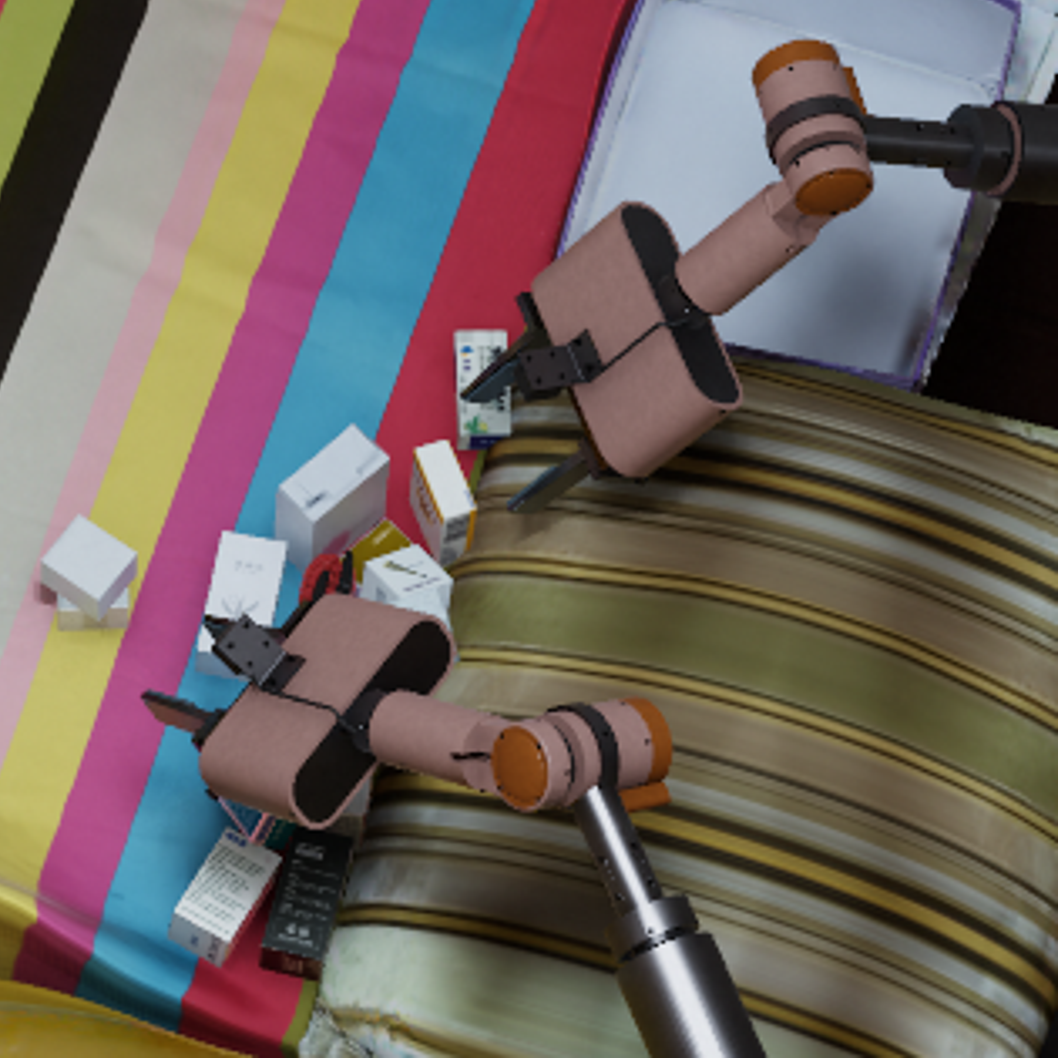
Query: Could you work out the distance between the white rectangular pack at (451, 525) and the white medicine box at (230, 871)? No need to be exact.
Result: 0.3m
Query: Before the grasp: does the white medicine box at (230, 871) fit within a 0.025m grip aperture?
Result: No
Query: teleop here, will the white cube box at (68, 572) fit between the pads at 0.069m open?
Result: Yes
